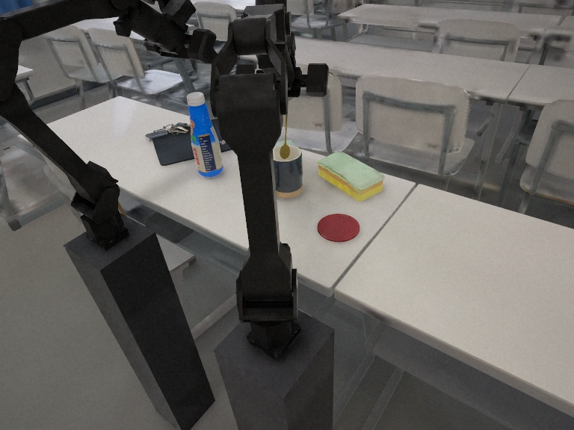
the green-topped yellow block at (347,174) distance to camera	36 inches
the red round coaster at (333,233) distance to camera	32 inches
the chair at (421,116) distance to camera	59 inches
